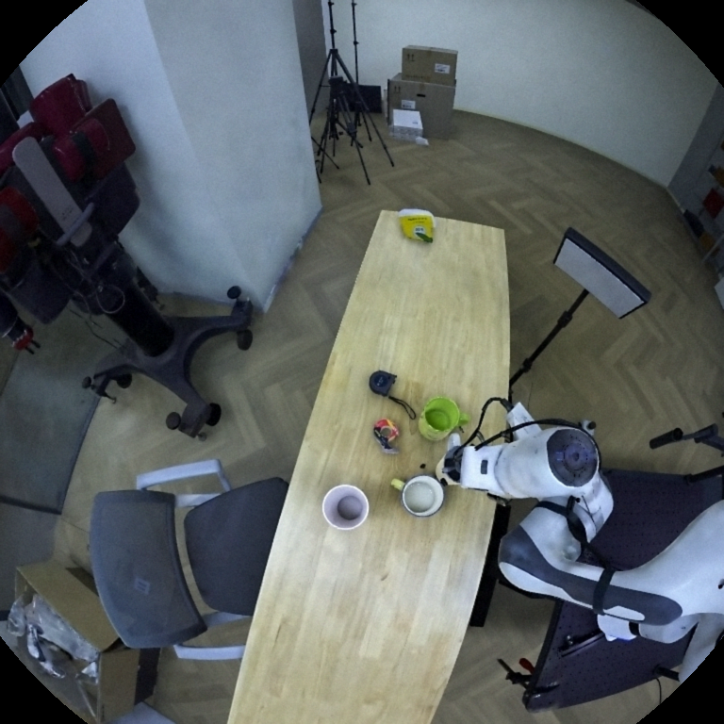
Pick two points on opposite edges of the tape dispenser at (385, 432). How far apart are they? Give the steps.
Physical span: about 8.7 cm
Opposite edges: (385, 418), (387, 453)
Span in the image = sqrt((387 - 385)^2 + (453 - 418)^2) = 35 px
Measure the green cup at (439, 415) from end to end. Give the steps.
Physical span: about 8.7 cm
Opposite edges: (430, 399), (449, 431)
Span in the image = sqrt((449 - 430)^2 + (431 - 399)^2) = 37 px
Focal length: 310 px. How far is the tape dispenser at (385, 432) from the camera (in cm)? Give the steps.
Depth = focal length * physical span / span in the image = 310 * 8.7 / 35 = 77.1 cm
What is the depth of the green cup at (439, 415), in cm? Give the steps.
Depth = focal length * physical span / span in the image = 310 * 8.7 / 37 = 72.9 cm
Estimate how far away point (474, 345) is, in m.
0.878
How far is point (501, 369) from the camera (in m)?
0.840
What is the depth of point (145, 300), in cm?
117.9
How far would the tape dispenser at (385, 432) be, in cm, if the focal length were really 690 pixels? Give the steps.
Depth = focal length * physical span / span in the image = 690 * 8.7 / 35 = 171.5 cm
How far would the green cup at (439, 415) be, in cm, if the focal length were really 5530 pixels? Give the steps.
Depth = focal length * physical span / span in the image = 5530 * 8.7 / 37 = 1300.3 cm
